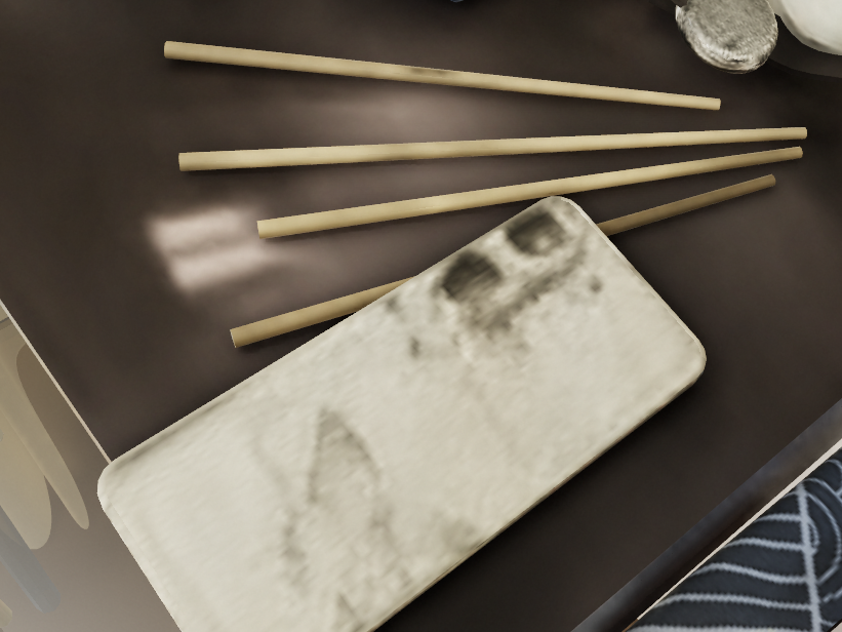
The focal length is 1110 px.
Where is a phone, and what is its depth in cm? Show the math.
Position in the image: (316, 522)
Endpoints: (159, 597), (657, 293)
Size in pixels = sqrt((657 - 159)^2 + (597 - 293)^2) = 583 px
Actual size ≈ 16.6 cm
Depth = focal length * actual size / size in pixels = 1110 * 16.6 / 583 = 31.6 cm
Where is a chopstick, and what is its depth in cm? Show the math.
Position in the image: (472, 196)
Endpoints: (258, 230), (802, 152)
Size in pixels = sqrt((802 - 258)^2 + (230 - 152)^2) = 550 px
Actual size ≈ 19.0 cm
Depth = focal length * actual size / size in pixels = 1110 * 19.0 / 550 = 38.3 cm
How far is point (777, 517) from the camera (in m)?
0.395
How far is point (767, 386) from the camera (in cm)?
34.6
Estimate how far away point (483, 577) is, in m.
0.305
